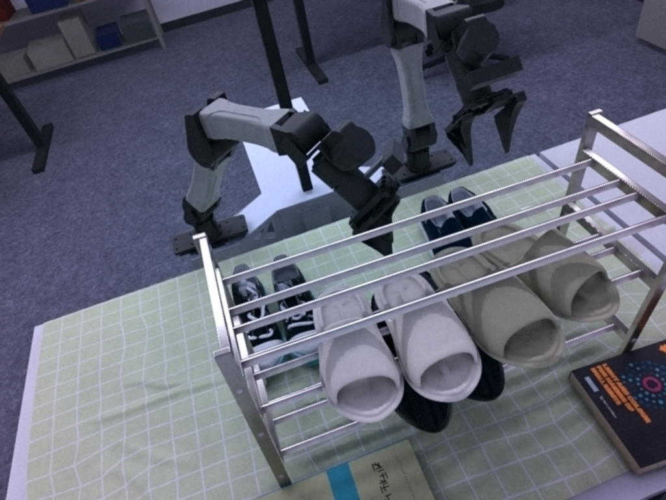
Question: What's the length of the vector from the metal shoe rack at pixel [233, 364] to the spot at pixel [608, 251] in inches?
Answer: 24.6 inches.

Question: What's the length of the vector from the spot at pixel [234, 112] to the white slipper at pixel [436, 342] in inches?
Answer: 20.7 inches.

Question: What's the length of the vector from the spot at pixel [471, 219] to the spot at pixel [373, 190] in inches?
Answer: 14.6 inches.

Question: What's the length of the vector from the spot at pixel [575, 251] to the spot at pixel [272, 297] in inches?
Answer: 16.6 inches.

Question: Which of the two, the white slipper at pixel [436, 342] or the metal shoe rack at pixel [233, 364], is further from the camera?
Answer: The white slipper.

